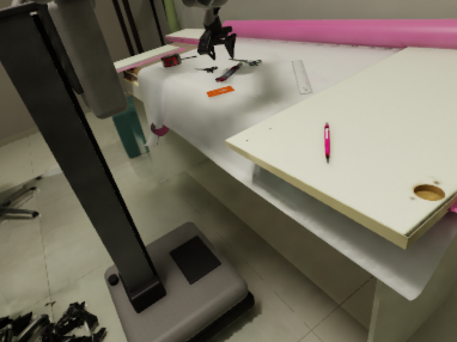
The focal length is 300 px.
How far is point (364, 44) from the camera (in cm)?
101.9
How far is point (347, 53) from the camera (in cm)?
102.7
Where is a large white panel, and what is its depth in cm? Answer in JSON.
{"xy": [401, 122], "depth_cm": 57.2}
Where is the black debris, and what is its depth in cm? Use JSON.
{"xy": [72, 315], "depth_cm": 132.0}
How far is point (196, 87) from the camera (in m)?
1.069
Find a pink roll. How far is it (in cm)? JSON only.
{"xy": [436, 34], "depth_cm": 82.8}
